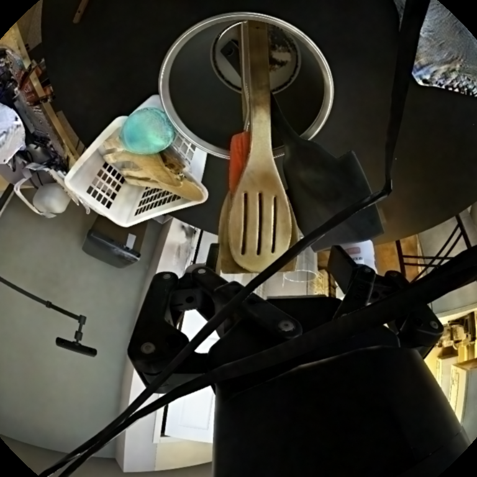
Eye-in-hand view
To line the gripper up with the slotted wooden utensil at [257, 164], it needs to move 0.012 m left.
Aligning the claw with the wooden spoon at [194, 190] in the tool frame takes 0.097 m left and 0.016 m up.
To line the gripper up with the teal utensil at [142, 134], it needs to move 0.137 m left.
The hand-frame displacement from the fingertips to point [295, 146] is 0.023 m right, 0.082 m up and 0.044 m forward.
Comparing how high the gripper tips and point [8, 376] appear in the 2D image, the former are higher.
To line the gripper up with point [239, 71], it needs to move 0.028 m left.
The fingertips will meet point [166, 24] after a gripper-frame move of 0.131 m left, 0.280 m up and 0.130 m forward.
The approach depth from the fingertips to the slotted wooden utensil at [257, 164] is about 0.042 m.
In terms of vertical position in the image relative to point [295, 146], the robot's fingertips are further down.
